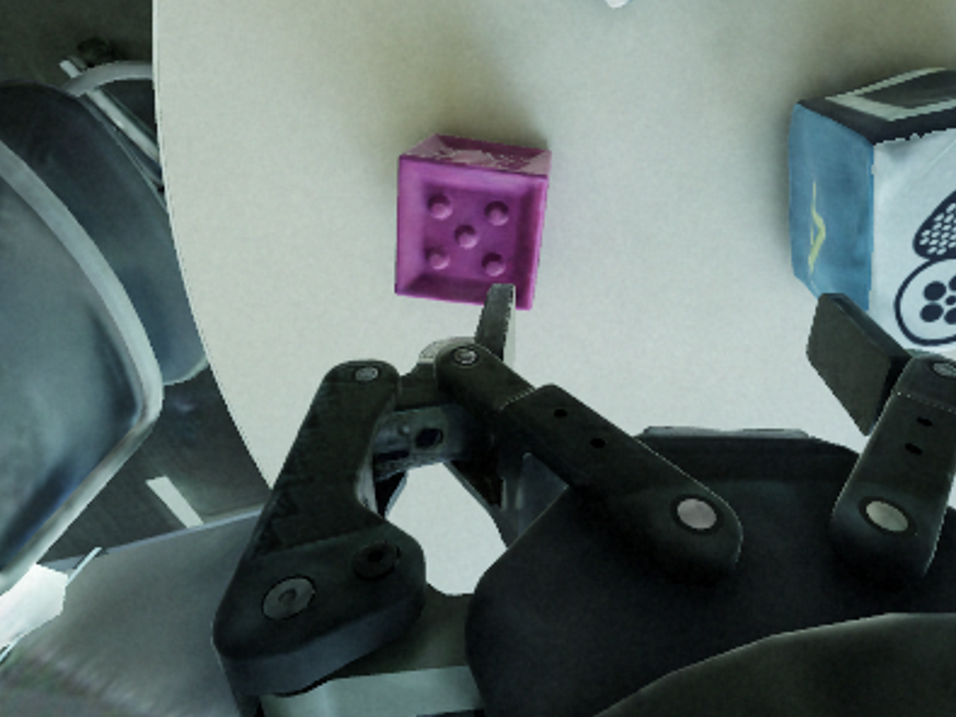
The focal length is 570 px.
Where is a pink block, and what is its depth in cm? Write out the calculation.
Location: (461, 190)
Endpoints: (397, 212), (541, 230)
Apparent size = sqrt((541 - 397)^2 + (230 - 212)^2) = 145 px
Actual size ≈ 5.3 cm
Distance from the camera = focal length * actual size / apparent size = 570 * 5.3 / 145 = 20.8 cm
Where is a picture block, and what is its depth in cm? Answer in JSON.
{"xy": [903, 163], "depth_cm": 16.9}
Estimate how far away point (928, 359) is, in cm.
12.0
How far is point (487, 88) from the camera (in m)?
0.24
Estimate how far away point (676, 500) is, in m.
0.08
